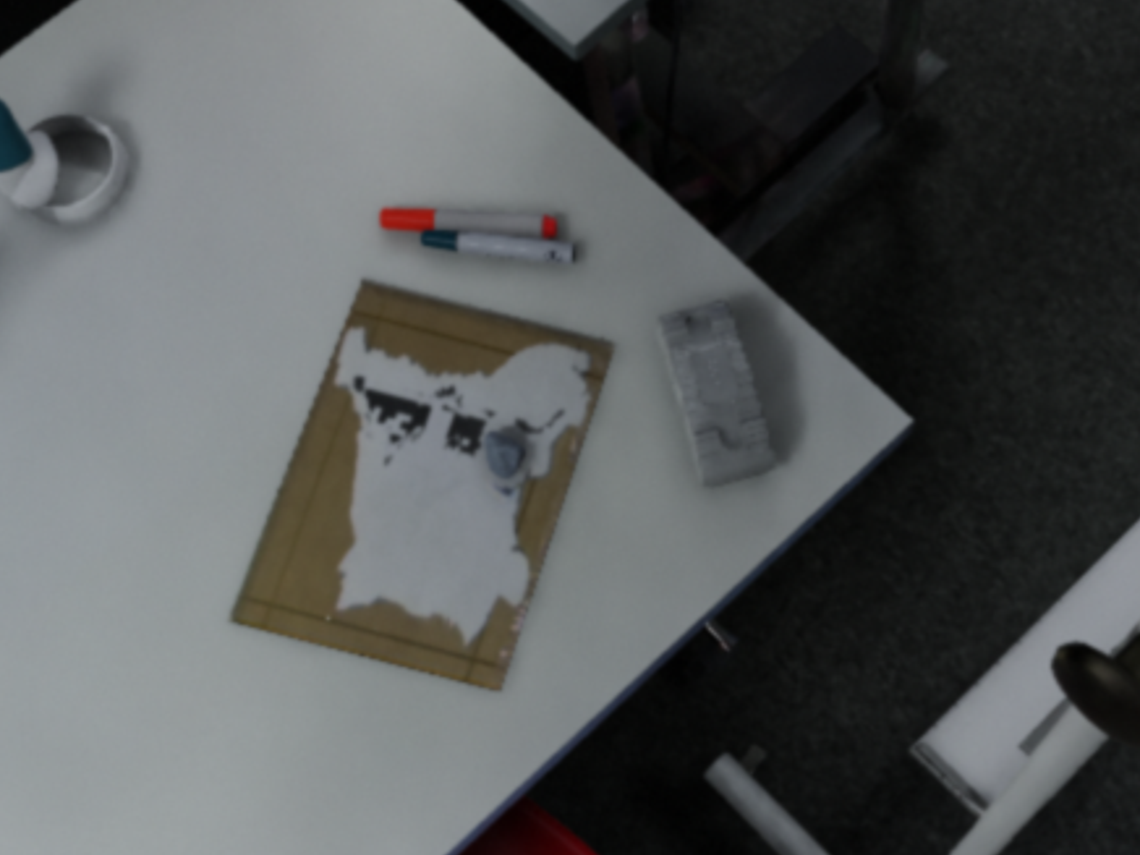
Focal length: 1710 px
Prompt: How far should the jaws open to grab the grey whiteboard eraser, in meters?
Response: Roughly 0.06 m

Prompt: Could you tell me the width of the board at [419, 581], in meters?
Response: Roughly 0.21 m

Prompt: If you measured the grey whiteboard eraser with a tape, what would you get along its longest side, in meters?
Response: Roughly 0.14 m

